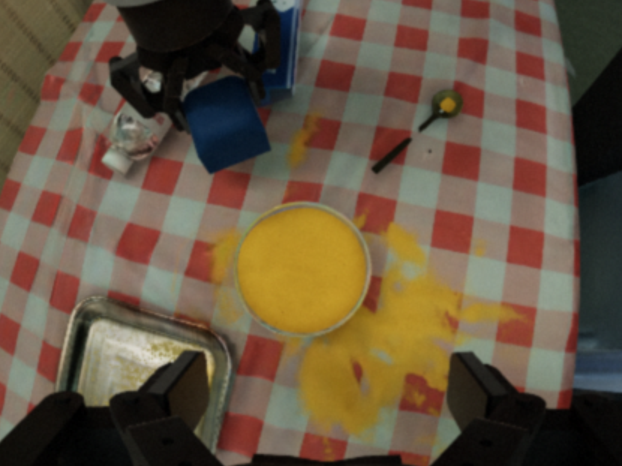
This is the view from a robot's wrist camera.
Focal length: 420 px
### Relative to the gripper's current aim, how far over and up or down is the blue toy block at pixel column 242, row 131 in centimeters?
7.1 cm to the left and 11.5 cm up.

### Relative to the gripper's current aim, how far over and up or down is the point at column 234, row 161 in centimeters?
8.5 cm to the left and 9.3 cm up.

### Relative to the gripper's current aim, how far over and up or down is the point at column 337, row 436 in centimeters?
0.8 cm to the right and 15.5 cm down.

### Relative to the gripper's current aim, how far over and up or down is the point at column 411, row 384 in centimeters?
7.5 cm to the right and 11.0 cm down.

### Could you estimate how far the point at column 411, row 384 is from the camera in centimeters?
About 36.0 cm.

